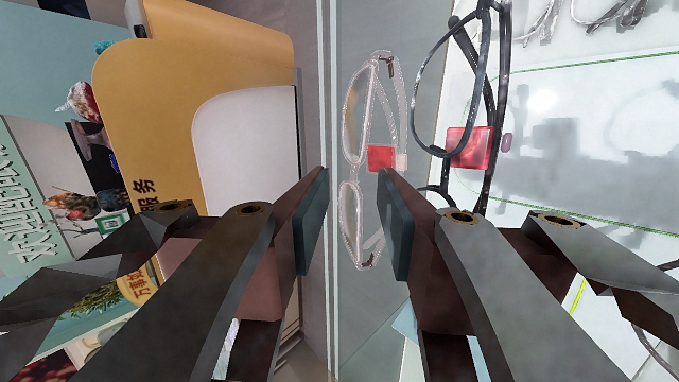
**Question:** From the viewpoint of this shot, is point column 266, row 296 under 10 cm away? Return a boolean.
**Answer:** True

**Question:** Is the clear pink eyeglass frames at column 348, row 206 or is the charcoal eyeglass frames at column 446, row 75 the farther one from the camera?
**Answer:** The clear pink eyeglass frames

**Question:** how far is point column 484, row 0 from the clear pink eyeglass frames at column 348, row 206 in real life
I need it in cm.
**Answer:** Approx. 12 cm

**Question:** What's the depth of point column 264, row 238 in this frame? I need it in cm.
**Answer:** Approx. 4 cm

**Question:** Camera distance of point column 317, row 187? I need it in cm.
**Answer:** Approx. 8 cm

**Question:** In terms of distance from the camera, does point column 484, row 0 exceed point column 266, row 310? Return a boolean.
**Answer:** True

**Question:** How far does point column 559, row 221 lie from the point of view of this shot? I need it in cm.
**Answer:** Approx. 4 cm

